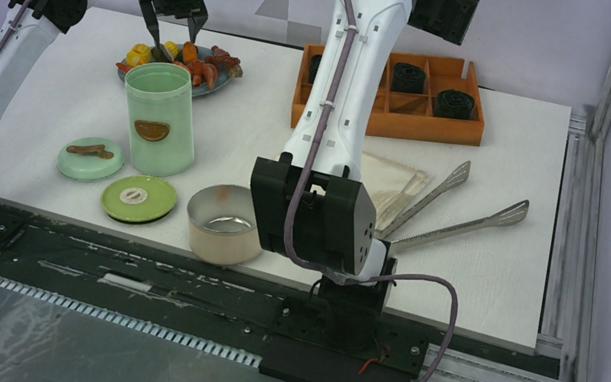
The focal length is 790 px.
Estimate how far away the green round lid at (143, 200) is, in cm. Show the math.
Actual span: about 11.6 cm
Edge pixels: (100, 200), (176, 200)
Span in the image = 176 - 100 = 76 px
Depth = focal length * actual span / span in the image = 790 * 11.6 / 76 = 120.6 cm
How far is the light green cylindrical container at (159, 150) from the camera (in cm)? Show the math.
Actual span: about 18.8 cm
Edge pixels: (157, 62), (161, 176)
Span in the image = sqrt((161 - 157)^2 + (176 - 62)^2) = 114 px
Depth = focal length * actual span / span in the image = 790 * 18.8 / 114 = 130.3 cm
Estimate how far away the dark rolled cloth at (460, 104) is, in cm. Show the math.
Actual span: about 6.9 cm
Edge pixels: (436, 102), (474, 106)
Span in the image = sqrt((474 - 436)^2 + (106 - 102)^2) = 38 px
Depth = focal length * actual span / span in the image = 790 * 6.9 / 38 = 143.4 cm
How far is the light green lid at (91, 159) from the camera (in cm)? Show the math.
Actual span: about 11.0 cm
Edge pixels: (56, 159), (125, 159)
Span in the image = 125 - 56 = 69 px
Depth = focal length * actual span / span in the image = 790 * 11.0 / 69 = 125.9 cm
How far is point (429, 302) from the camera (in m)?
1.099
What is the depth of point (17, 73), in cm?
112.8
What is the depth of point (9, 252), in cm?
112.4
